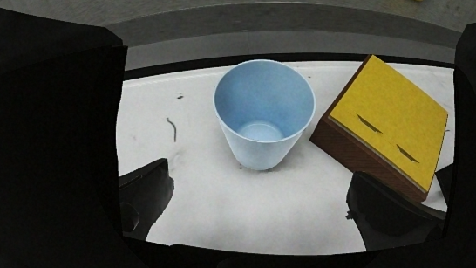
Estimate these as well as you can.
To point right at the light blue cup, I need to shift 0.2 cm to the left and 3.4 cm up.
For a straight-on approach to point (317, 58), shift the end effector 7.9 cm to the right and 6.6 cm up.
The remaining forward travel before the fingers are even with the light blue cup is 10.4 cm.
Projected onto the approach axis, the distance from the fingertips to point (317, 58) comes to 22.6 cm.
